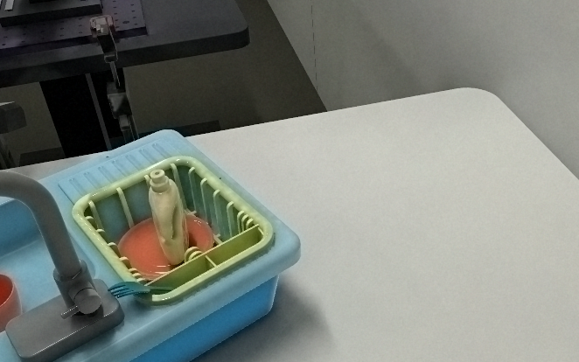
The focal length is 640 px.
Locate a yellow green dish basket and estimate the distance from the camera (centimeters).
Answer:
[201, 271], 59.5 centimeters

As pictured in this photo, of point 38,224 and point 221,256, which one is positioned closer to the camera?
point 38,224

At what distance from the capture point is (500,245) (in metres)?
0.710

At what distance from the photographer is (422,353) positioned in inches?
23.67

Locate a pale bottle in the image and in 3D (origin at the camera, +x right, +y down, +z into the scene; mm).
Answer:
[171, 208], at (-111, 27, 619)

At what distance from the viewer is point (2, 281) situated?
0.624m

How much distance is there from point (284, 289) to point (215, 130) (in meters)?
1.155

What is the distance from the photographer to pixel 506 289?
0.656 m

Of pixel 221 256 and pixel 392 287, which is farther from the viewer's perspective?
pixel 392 287

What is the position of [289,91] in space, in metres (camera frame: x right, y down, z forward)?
(0.003, -0.325, 2.341)

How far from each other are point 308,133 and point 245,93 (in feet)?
4.807

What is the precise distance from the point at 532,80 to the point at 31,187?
0.673 m

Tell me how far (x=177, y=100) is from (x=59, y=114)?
1.285 metres

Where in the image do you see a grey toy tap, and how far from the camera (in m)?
(36, 345), 0.502 m

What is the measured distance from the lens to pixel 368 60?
161.1 centimetres

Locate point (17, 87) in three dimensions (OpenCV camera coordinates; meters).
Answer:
(-1.016, -0.348, 2.494)

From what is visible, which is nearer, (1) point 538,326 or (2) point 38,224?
(2) point 38,224

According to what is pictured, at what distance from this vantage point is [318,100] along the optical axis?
7.459ft

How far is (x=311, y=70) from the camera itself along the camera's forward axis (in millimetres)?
2338

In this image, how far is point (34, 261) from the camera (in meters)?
0.687
